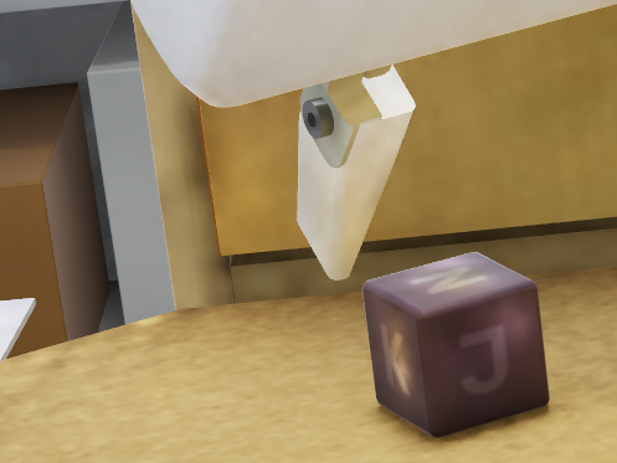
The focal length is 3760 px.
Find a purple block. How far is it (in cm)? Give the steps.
Position in the image: (487, 368)
Edges: (371, 355), (542, 333)
Size in the image = sqrt((542 - 371)^2 + (355 - 333)^2) = 172 px
Actual size: about 4.2 cm
Depth = focal length * actual size / size in the image = 3760 * 4.2 / 172 = 91.8 cm
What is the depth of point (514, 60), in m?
0.957
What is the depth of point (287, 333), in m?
0.950
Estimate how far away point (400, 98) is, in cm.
74.8
